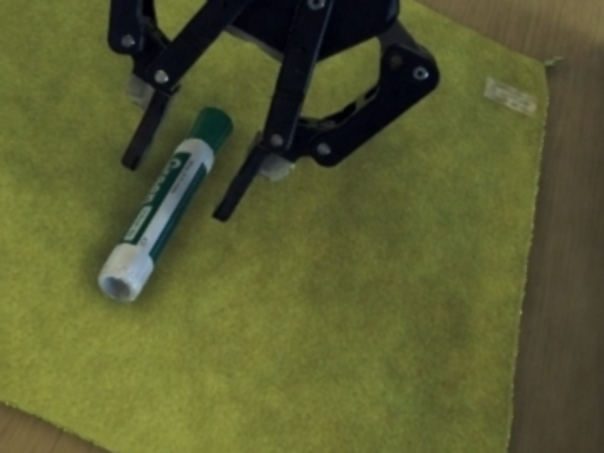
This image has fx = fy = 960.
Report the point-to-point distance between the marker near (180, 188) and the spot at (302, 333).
~84mm
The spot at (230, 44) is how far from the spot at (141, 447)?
~240mm
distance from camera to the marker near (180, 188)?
~422mm
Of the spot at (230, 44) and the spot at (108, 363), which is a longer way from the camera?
the spot at (230, 44)
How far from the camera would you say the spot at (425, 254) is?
~490mm
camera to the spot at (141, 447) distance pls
~364mm
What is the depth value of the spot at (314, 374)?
~418mm
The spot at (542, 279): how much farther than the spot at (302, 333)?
~93mm
